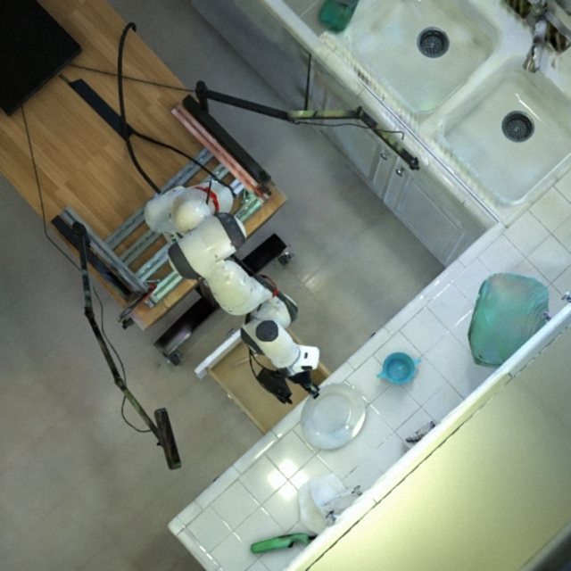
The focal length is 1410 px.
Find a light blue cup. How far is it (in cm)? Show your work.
Pixel: (401, 363)
Edge pixels: (383, 362), (413, 373)
Apparent span = sqrt((413 - 383)**2 + (373 - 362)**2) = 32 px
Real span ~ 9.7 cm
Depth = focal length * real span / apparent span = 1410 * 9.7 / 32 = 427.4 cm
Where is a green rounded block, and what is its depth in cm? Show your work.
Pixel: (335, 18)
Edge pixels: (320, 9), (349, 18)
Apparent span = sqrt((349 - 320)**2 + (18 - 9)**2) = 30 px
Real span ~ 9.6 cm
Depth = focal length * real span / apparent span = 1410 * 9.6 / 30 = 451.2 cm
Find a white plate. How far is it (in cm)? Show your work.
Pixel: (343, 406)
Edge pixels: (307, 440), (357, 390)
Apparent span = sqrt((357 - 307)**2 + (440 - 390)**2) = 71 px
Real span ~ 21.1 cm
Depth = focal length * real span / apparent span = 1410 * 21.1 / 71 = 419.0 cm
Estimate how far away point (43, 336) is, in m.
5.25
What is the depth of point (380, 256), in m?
5.31
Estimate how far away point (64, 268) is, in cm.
529.5
